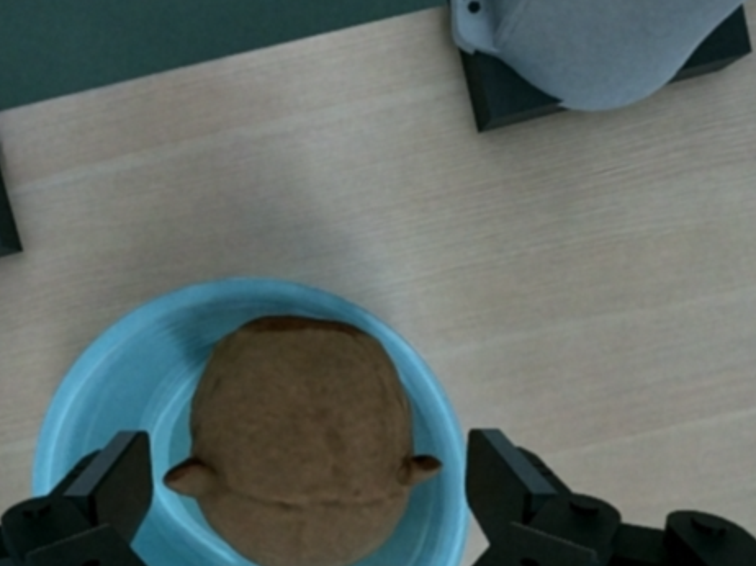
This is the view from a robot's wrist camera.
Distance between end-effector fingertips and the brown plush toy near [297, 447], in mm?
Approx. 42 millimetres
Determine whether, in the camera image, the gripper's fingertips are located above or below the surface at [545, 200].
Below
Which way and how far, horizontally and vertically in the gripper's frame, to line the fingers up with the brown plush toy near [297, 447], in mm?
Left: 4 millimetres and down: 15 millimetres
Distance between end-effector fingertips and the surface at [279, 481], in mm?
Approx. 49 millimetres
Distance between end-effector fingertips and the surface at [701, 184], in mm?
Approx. 384 millimetres
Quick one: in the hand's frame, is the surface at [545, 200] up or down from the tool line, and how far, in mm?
Up: 76 millimetres
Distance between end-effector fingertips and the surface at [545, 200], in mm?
Approx. 312 millimetres
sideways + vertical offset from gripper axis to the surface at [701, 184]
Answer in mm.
Right: 275 millimetres and up: 87 millimetres
